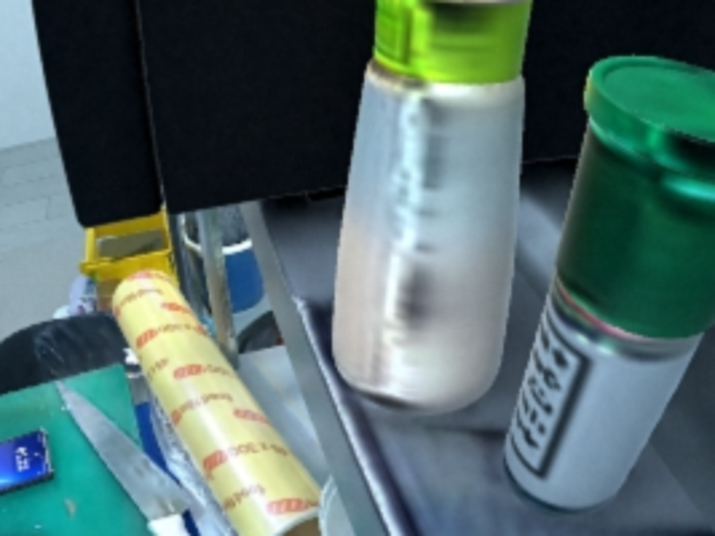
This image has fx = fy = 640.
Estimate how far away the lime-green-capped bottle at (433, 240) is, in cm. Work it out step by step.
Physical size ~ 3.4 cm
Endpoints: (340, 229), (513, 251)
Size in the image = sqrt((513 - 340)**2 + (251 - 229)**2) = 174 px
Depth = focal length * physical size / size in the image = 640 * 3.4 / 174 = 12.5 cm
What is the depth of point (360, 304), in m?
0.127
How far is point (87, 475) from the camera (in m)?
0.679
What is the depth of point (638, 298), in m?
0.082
